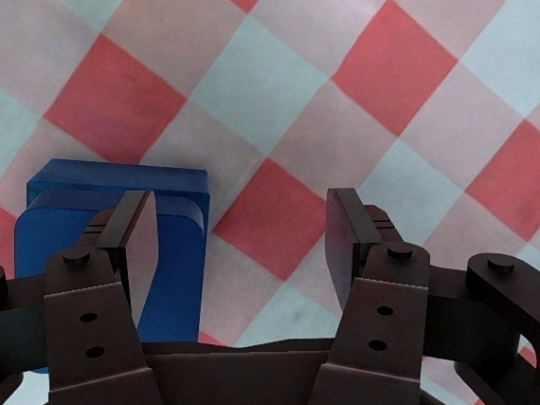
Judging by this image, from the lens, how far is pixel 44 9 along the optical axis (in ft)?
0.72

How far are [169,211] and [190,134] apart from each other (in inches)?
2.24

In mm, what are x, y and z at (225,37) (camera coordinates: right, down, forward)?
(-18, -66, 231)

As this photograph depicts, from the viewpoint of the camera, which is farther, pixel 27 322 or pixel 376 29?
pixel 376 29

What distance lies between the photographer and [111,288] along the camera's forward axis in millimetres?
94

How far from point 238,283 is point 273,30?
0.11m

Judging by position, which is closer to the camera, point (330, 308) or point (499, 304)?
point (499, 304)

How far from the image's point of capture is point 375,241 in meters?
0.12

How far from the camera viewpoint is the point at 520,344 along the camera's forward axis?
0.959ft

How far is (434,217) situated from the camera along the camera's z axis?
264 millimetres

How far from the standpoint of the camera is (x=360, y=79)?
0.24m

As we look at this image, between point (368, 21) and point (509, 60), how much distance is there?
0.07m

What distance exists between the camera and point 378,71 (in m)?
0.24

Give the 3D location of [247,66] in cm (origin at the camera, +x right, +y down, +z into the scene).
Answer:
(-0.9, -5.5, 23.5)

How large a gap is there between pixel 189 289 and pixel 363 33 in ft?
0.41

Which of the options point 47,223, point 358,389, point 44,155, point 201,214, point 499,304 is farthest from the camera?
point 44,155

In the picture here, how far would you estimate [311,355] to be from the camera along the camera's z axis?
0.09 metres

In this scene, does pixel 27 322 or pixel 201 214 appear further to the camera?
pixel 201 214

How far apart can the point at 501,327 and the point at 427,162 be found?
155mm

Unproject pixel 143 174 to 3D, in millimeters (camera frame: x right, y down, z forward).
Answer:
(-49, -11, 225)

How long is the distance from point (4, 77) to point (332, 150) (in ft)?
0.44

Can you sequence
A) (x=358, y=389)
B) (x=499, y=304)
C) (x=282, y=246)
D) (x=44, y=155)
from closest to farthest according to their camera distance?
1. (x=358, y=389)
2. (x=499, y=304)
3. (x=44, y=155)
4. (x=282, y=246)

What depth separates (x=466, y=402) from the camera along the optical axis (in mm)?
297
